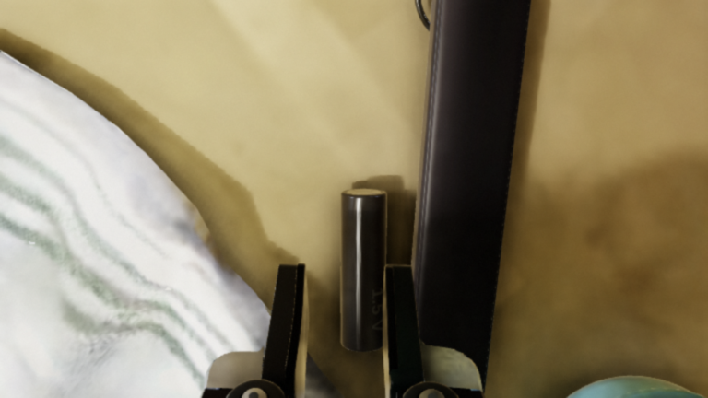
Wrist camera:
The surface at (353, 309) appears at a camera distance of 18.3 cm.
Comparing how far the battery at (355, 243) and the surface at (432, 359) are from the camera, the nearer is the surface at (432, 359).
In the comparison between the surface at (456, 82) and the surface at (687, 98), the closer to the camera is the surface at (456, 82).
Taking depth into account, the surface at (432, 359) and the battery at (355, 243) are 5.8 cm apart.
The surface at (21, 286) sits 16.9 cm from the camera.
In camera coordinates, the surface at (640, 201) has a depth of 19.9 cm.
